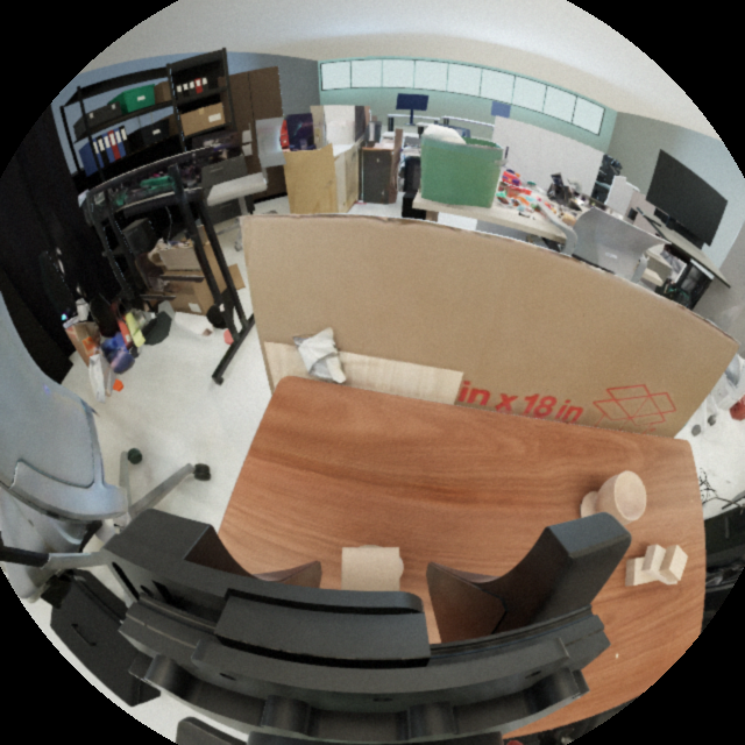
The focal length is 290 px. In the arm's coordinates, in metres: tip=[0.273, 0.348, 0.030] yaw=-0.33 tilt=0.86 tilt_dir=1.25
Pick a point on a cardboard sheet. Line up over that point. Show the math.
Cardboard sheet: at (495, 318)
Going straight down, the gripper lands at: (374, 567)
Gap right in the picture ≈ 0.103 m
Gap up in the picture ≈ 0.186 m
Picture right, in the arm's axes = (cos(yaw), sin(yaw)) = (cos(-0.33), sin(-0.33)) = (0.946, -0.324)
Picture up, in the arm's axes = (-sin(yaw), cos(yaw)) = (0.324, 0.946)
Move = gap right × picture right + gap up × picture up = 0.103 × (0.946, -0.324) + 0.186 × (0.324, 0.946) = (0.158, 0.143) m
Target = tip + move = (0.273, 0.348) + (0.158, 0.143) = (0.431, 0.491) m
Length of the move = √(0.158² + 0.143²) = 0.213 m
Lined up before the move (within 0.02 m)? 0.213 ≥ 0.02, so no
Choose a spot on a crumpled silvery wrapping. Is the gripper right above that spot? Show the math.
Crumpled silvery wrapping: at (317, 359)
Going straight down, the gripper lands at: (374, 567)
Gap right in the picture ≈ -0.062 m
Gap up in the picture ≈ 0.193 m
Picture right, in the arm's axes = (cos(yaw), sin(yaw)) = (cos(-0.33), sin(-0.33)) = (0.946, -0.324)
Picture up, in the arm's axes = (-sin(yaw), cos(yaw)) = (0.324, 0.946)
Move = gap right × picture right + gap up × picture up = -0.062 × (0.946, -0.324) + 0.193 × (0.324, 0.946) = (0.004, 0.203) m
Target = tip + move = (0.273, 0.348) + (0.004, 0.203) = (0.277, 0.551) m
Length of the move = √(0.004² + 0.203²) = 0.203 m
Lined up (within 0.02 m)? 0.203 ≥ 0.02, so no
